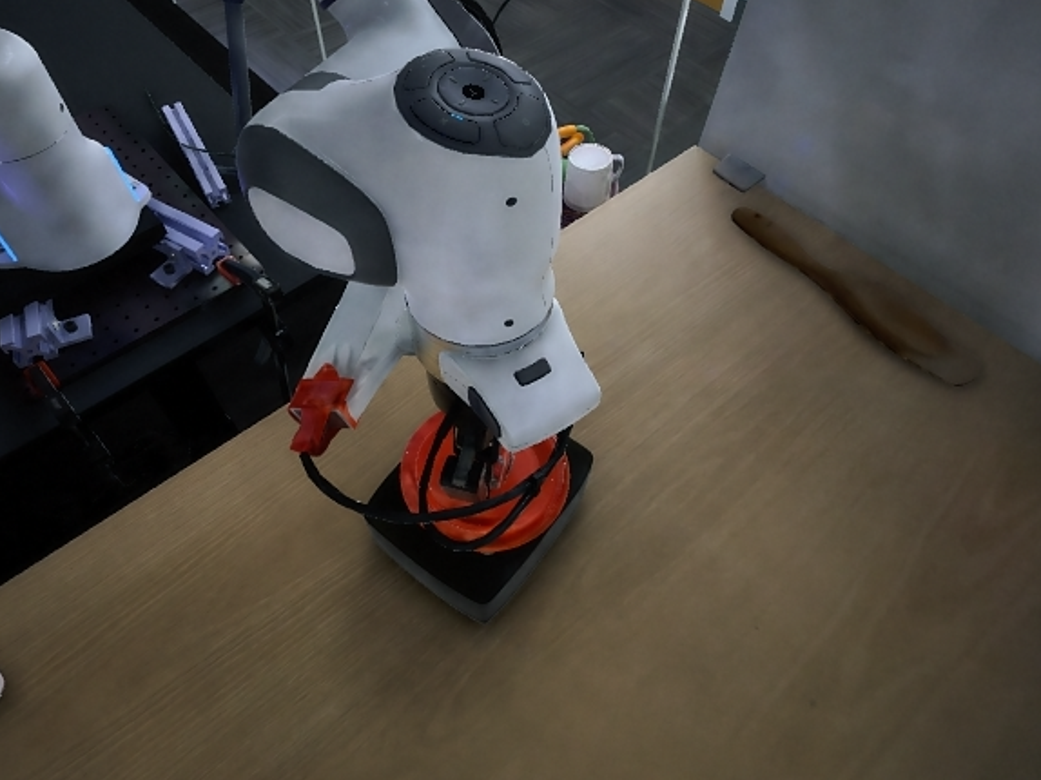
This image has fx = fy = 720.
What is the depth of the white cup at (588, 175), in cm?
108.0
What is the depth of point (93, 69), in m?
1.18
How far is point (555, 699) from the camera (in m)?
0.58
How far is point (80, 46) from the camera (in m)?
1.22
